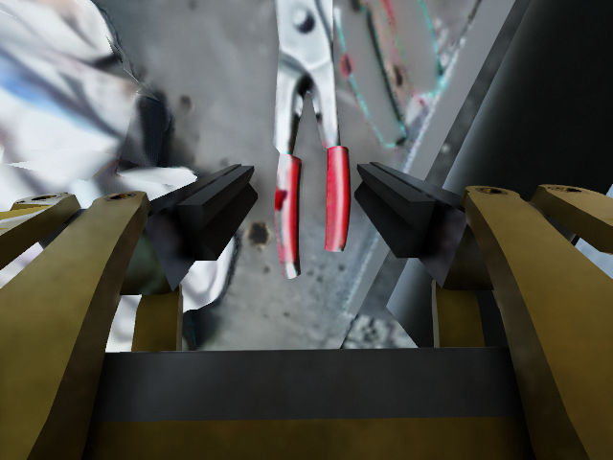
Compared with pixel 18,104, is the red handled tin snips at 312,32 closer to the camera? no
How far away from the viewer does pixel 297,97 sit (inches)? Roughly 4.6 in.
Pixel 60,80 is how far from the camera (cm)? Estimated at 9.6 cm.
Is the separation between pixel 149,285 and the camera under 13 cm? yes
